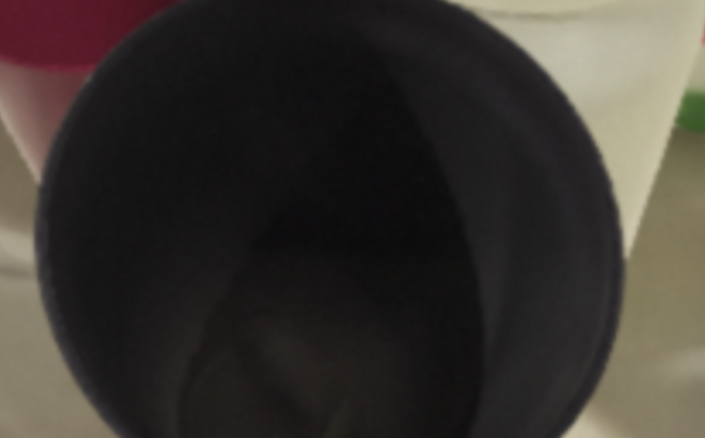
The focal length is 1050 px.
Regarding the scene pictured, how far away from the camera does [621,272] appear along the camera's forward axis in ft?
0.463

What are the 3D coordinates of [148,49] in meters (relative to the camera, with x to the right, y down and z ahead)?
(-0.030, -0.025, 0.150)

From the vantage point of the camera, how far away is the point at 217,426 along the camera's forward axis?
26.8 centimetres

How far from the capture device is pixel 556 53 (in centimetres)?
22.0

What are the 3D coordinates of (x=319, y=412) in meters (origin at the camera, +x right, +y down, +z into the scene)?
(-0.009, 0.049, 0.273)

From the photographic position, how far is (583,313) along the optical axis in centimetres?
14.9

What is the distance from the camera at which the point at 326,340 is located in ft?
0.892

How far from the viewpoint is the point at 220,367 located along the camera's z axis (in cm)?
27.3

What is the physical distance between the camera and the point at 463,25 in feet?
0.509

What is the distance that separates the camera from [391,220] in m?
0.209

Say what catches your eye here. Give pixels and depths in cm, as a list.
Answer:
- cup [326, 179]: 20.6 cm
